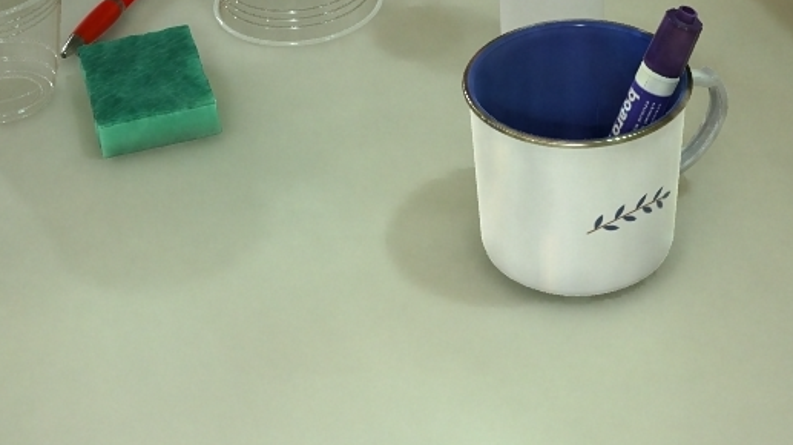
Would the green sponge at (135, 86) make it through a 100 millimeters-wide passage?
Yep
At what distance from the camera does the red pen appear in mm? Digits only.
863
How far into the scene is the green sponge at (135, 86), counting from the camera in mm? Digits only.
787
